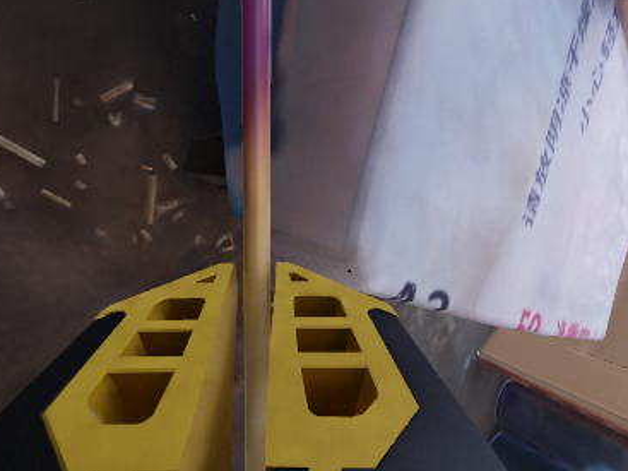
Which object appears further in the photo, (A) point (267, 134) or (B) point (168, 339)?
(A) point (267, 134)

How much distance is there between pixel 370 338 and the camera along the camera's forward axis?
0.202 feet

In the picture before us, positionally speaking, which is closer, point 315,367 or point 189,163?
point 315,367

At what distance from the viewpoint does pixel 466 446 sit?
0.043 metres

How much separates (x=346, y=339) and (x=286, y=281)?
0.85 inches

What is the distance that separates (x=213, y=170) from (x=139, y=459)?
287 mm

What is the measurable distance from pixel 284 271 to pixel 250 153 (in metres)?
0.034

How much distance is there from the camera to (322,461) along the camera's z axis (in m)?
0.039

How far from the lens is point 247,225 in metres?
0.091

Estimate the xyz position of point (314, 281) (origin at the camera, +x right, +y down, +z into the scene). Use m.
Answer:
(-0.001, 0.011, 0.082)

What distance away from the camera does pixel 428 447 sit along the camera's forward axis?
0.042m

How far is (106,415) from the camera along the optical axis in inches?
1.94

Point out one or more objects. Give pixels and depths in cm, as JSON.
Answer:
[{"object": "thin stick", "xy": [260, 315], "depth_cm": 9.5}]

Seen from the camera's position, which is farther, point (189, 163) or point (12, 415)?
point (189, 163)

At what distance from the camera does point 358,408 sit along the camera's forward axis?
2.40 inches

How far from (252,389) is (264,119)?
0.260 ft

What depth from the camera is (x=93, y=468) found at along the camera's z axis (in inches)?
1.39

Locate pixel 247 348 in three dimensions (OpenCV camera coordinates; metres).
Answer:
(-0.021, 0.033, 0.097)
